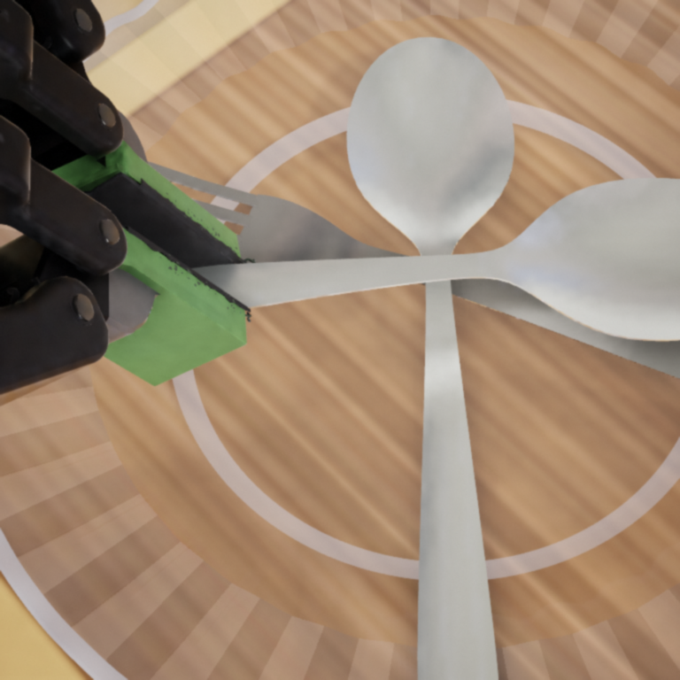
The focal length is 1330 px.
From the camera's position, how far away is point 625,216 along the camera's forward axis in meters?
0.27

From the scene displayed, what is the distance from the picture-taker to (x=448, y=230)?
0.30 m

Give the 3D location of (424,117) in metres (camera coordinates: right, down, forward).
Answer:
(0.020, -0.053, 0.318)

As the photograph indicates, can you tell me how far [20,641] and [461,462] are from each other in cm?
10.2

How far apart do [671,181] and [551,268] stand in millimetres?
34

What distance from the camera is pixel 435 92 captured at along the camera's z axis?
321mm

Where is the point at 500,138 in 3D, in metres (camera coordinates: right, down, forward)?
(0.038, -0.047, 0.311)

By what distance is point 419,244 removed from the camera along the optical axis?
0.30m

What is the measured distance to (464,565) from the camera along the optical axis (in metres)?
0.26

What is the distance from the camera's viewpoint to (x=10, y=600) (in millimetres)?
289

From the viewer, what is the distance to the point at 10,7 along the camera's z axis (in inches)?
8.34

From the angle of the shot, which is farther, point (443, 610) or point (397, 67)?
point (397, 67)

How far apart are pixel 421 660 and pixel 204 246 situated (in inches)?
3.54

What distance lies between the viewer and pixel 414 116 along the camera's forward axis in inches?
12.54

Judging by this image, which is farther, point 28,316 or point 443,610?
point 443,610

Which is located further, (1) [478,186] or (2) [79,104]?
(1) [478,186]

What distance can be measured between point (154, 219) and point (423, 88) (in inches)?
3.95
